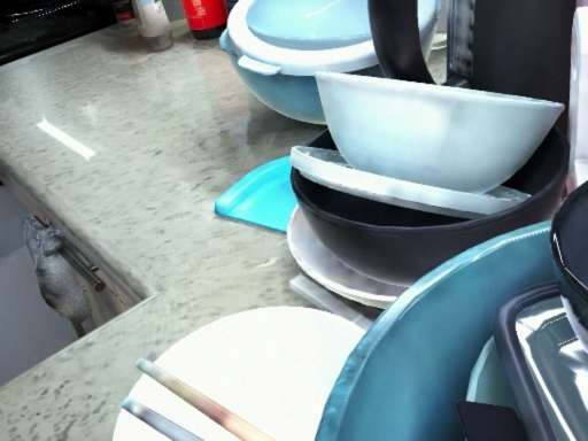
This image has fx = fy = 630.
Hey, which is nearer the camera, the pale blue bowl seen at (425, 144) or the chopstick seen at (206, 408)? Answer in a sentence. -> For the pale blue bowl seen at (425, 144) versus the chopstick seen at (206, 408), closer to the camera is the chopstick.
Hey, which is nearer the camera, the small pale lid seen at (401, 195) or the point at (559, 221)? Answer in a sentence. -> For the small pale lid seen at (401, 195) versus the point at (559, 221), closer to the camera is the point at (559, 221).
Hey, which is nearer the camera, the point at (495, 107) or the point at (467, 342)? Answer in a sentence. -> For the point at (495, 107) versus the point at (467, 342), closer to the camera is the point at (467, 342).
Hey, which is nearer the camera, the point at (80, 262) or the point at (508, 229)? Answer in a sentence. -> For the point at (80, 262) versus the point at (508, 229), closer to the camera is the point at (508, 229).
